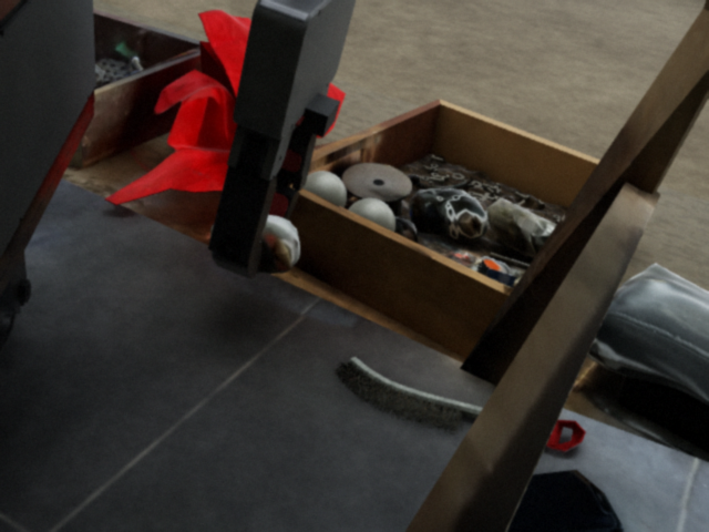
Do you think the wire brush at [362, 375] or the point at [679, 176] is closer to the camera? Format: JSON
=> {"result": "wire brush at [362, 375]"}
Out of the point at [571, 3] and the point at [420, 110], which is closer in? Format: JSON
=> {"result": "point at [420, 110]"}
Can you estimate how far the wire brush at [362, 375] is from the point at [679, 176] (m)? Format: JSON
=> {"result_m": 0.871}
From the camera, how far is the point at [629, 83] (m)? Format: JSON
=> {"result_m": 1.843}
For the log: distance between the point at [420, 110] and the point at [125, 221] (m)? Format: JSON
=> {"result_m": 0.484}
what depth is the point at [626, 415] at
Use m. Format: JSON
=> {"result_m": 0.869}
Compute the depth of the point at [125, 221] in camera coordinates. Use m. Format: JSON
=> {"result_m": 1.027}
